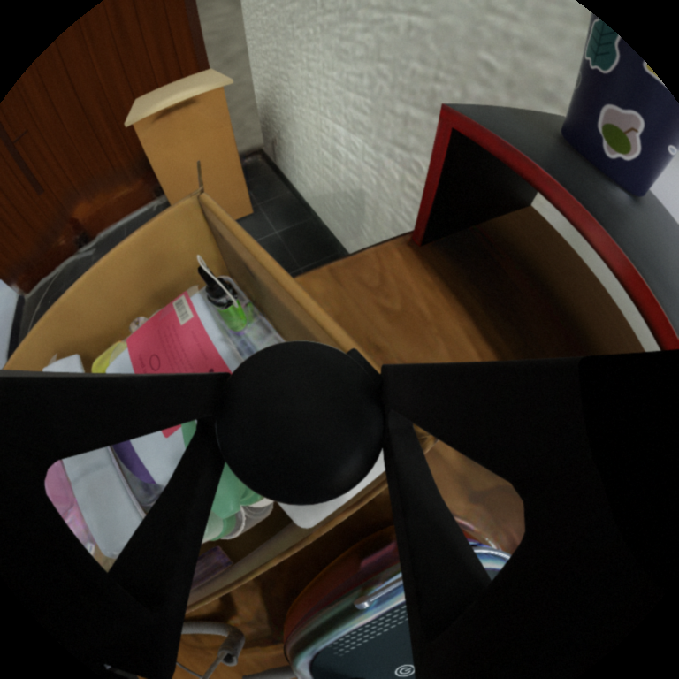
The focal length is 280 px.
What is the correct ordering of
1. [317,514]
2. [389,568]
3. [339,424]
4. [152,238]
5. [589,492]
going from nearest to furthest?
[589,492], [339,424], [317,514], [389,568], [152,238]

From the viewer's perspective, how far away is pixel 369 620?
93 millimetres

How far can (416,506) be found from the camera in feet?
0.15

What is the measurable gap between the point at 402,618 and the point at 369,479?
9.5cm

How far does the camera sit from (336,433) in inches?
2.40

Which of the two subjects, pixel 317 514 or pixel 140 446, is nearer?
pixel 317 514

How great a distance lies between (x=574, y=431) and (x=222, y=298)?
7.56 inches

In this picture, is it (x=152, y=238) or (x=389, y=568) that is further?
(x=152, y=238)

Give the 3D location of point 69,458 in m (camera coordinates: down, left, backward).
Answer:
(0.075, 0.170, -0.110)

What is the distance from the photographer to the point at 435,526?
43 mm

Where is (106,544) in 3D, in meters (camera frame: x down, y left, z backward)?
(0.115, 0.131, -0.091)

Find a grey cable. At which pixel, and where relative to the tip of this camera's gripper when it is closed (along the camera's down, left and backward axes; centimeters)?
(237,636), offset (18.6, 5.9, -3.1)

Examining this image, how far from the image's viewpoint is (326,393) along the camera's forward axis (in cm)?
6.5

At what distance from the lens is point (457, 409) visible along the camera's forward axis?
1.10 inches

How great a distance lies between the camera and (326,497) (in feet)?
0.18

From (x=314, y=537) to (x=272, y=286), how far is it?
12.4 cm

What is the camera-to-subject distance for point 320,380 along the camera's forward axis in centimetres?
6.6

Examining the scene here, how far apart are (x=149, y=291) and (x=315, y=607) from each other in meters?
0.26
